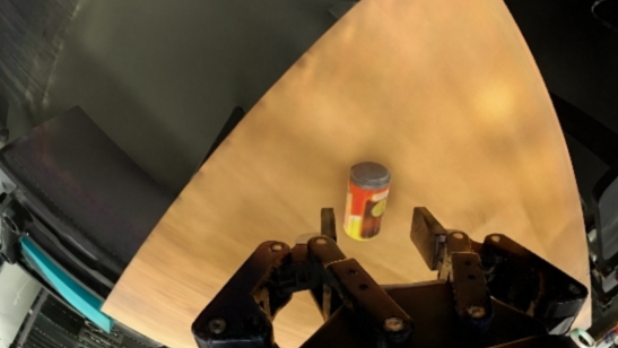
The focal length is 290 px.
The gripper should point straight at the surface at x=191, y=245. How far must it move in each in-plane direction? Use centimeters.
14.5 to the left / 5.5 down
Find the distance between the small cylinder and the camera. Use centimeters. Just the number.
18.7
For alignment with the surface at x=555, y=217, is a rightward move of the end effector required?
Yep.
